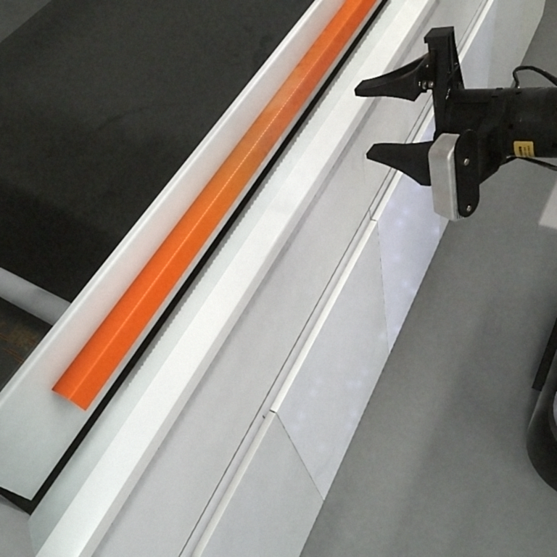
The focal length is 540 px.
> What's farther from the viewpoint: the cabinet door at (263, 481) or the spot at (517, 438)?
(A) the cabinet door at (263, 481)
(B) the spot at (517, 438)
B
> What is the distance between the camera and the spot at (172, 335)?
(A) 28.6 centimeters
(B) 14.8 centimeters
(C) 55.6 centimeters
C
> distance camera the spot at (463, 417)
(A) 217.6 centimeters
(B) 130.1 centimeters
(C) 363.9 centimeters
B
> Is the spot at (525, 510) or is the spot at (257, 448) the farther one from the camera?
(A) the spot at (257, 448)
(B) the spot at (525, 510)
B
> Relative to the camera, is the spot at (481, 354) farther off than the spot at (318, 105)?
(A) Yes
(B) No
A
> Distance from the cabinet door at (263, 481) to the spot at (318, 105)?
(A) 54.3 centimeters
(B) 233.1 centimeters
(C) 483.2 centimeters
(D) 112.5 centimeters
A
